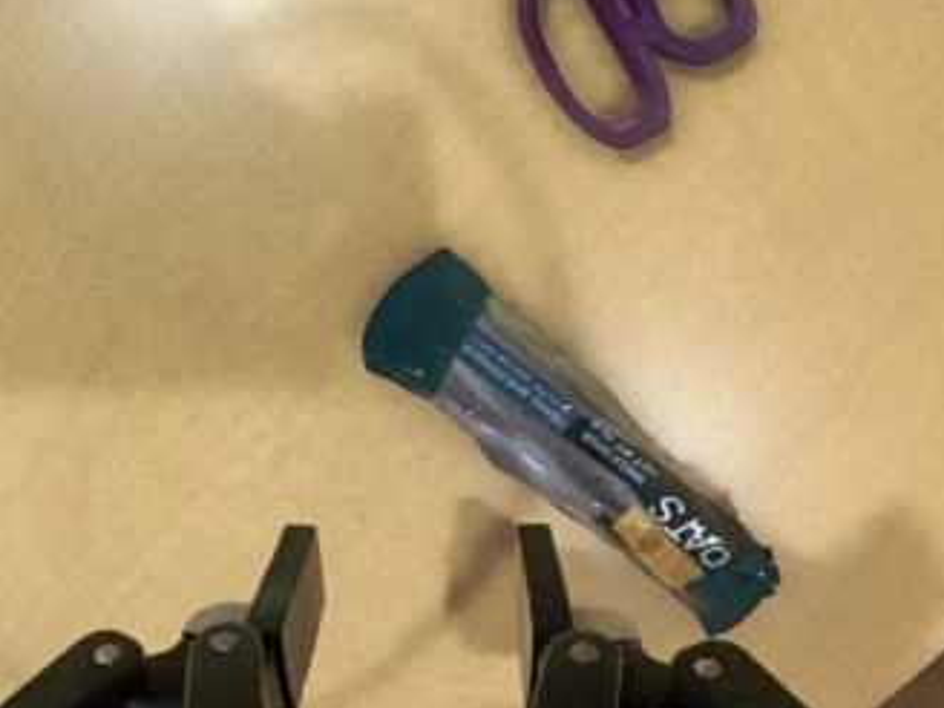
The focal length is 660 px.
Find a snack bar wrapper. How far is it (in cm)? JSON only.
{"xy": [723, 574], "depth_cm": 20.2}
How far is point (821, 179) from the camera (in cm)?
18.6
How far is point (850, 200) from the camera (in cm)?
18.8
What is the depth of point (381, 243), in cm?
19.3
